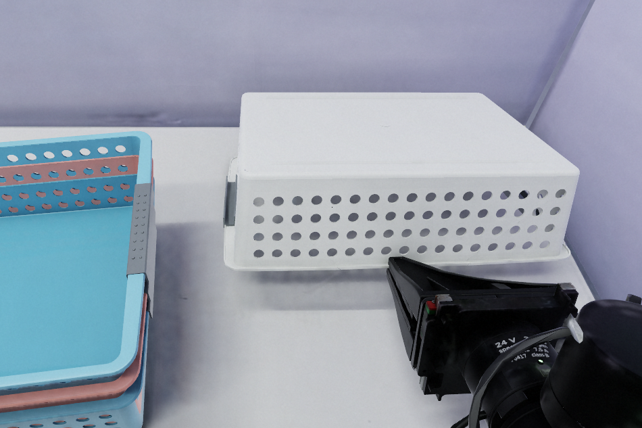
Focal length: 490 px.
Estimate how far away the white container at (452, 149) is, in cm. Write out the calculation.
Real size ≈ 31.2 cm
Opposite edges: (225, 182), (577, 182)
Size in pixels = 577 - 225 = 352 px
Depth = focal length * real size / size in pixels = 490 * 31.2 / 352 = 43.4 cm
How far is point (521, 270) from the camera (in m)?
0.482
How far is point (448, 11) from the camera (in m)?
0.531
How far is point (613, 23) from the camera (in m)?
0.496
